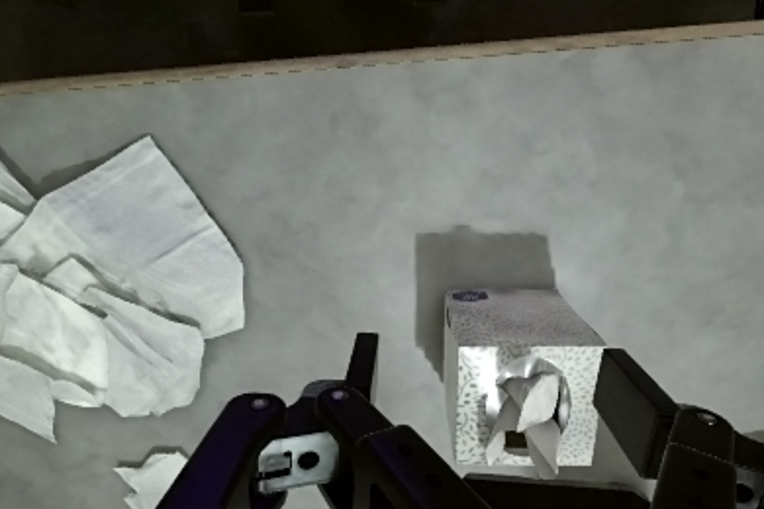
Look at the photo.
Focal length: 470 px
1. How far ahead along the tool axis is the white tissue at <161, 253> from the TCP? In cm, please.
27.6cm
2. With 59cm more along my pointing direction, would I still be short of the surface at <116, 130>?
nope
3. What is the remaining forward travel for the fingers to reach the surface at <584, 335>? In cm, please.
19.9cm
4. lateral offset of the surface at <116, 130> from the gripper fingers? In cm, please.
left 30.8cm
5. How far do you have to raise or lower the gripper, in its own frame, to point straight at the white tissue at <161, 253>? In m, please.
down 0.040m
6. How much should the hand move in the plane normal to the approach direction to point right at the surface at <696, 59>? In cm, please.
right 21.8cm / up 13.3cm
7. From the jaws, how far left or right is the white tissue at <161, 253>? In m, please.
left 0.269m
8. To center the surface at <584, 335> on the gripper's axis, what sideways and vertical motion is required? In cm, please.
right 11.3cm / down 8.2cm
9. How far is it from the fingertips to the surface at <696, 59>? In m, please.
0.400m
